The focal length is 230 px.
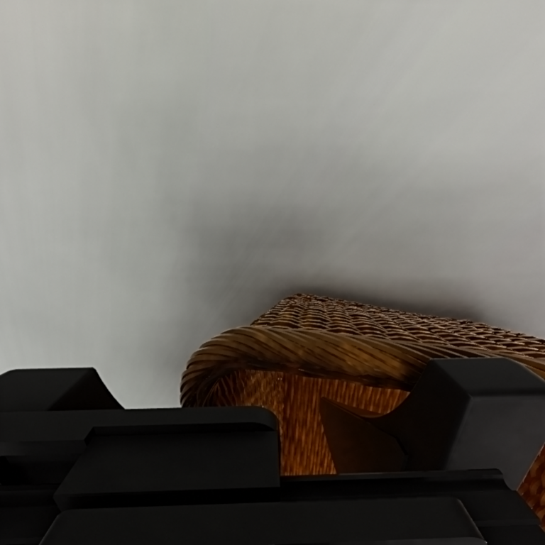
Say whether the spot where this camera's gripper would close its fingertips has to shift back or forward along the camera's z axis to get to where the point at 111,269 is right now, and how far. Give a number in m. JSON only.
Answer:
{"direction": "forward", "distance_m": 0.056}

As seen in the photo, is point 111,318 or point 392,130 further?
point 111,318

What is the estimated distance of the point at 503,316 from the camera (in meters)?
0.139

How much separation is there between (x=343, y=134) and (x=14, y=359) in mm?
447

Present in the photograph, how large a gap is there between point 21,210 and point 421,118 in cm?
31.2

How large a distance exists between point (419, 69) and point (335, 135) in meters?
0.045

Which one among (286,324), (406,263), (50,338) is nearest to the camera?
(286,324)

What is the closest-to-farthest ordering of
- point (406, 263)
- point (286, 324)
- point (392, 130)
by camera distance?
point (286, 324) → point (392, 130) → point (406, 263)

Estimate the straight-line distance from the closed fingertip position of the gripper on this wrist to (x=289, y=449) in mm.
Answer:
104

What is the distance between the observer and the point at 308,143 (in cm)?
13.3

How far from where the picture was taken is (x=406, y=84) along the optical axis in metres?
0.114

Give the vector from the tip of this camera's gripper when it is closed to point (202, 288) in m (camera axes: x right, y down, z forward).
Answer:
(-0.054, -0.071, 0.039)

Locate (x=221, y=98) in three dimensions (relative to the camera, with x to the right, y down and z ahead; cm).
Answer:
(-3.0, -10.3, 13.6)

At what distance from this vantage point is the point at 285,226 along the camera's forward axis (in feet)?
0.502

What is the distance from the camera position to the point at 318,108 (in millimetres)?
126

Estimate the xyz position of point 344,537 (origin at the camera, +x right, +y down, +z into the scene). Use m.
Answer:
(0.008, 0.028, 0.025)

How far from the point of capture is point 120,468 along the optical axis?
0.032 meters

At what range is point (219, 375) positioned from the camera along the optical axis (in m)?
0.078

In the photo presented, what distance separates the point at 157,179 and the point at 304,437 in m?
0.234

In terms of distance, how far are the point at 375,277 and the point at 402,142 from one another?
0.077 metres

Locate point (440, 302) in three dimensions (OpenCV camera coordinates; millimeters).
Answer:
(105, 19, 146)

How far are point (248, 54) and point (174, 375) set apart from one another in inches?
10.23

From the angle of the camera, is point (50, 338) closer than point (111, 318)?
No

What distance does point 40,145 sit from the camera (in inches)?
7.00

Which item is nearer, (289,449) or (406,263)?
(406,263)

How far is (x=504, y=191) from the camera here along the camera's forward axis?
0.119 meters

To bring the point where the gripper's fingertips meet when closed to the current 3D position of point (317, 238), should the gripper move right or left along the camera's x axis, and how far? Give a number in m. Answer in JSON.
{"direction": "right", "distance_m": 0.032}
